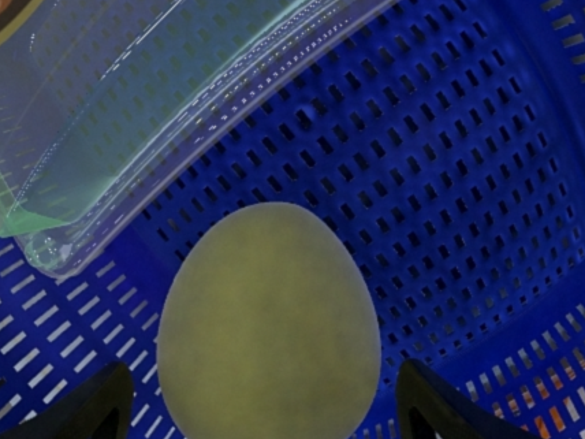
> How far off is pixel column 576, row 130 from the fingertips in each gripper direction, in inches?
right: 5.0 / up: 3.2 / forward: 1.2
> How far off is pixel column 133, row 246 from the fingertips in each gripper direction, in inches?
left: 2.4 / up: 0.5 / forward: 2.4
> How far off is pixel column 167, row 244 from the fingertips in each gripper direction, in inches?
left: 1.6 / up: 0.7 / forward: 2.1
